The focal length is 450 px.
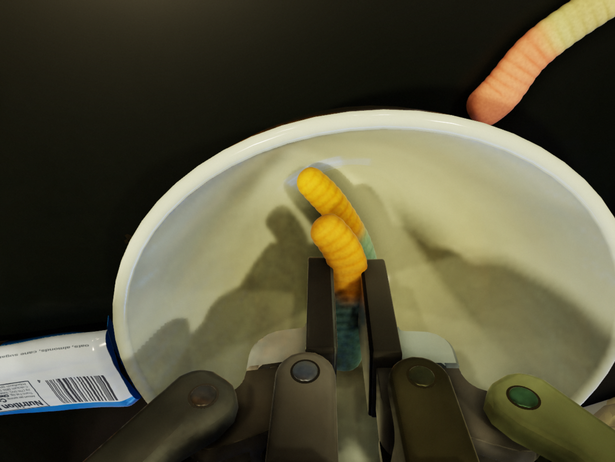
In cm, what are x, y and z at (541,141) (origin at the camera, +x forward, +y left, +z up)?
(14.3, -7.4, 2.8)

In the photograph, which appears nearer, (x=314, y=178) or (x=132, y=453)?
(x=132, y=453)

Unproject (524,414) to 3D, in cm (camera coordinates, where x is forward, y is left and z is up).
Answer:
(7.8, -3.8, -3.2)

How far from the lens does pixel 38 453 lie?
0.244 metres

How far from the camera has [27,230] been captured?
0.542ft

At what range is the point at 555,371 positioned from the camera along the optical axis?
0.383ft

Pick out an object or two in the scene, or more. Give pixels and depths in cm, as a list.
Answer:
- gummy worm (540, 43): 12.0 cm

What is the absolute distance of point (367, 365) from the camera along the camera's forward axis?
0.342 feet

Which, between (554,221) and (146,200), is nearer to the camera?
(554,221)

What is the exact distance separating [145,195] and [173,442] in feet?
0.331

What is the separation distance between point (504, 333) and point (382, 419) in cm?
6.0

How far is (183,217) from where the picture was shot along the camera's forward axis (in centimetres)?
10.3

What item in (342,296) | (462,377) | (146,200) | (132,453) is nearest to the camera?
(132,453)

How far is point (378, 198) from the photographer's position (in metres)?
0.149

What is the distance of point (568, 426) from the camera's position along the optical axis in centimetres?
7.7

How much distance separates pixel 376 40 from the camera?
12.8 cm

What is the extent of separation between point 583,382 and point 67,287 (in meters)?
0.178

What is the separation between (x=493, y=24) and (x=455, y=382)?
3.79 inches
